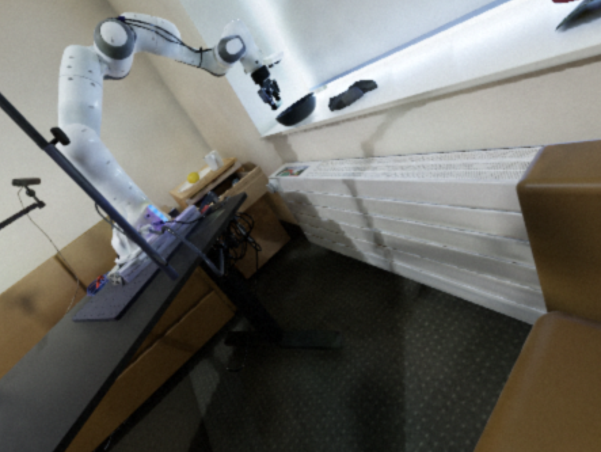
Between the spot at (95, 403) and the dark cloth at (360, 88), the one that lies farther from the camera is the dark cloth at (360, 88).
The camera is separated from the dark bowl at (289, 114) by 105.3 centimeters.
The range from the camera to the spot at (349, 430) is 93.9 centimeters.
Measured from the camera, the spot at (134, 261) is 73.5 centimeters away.
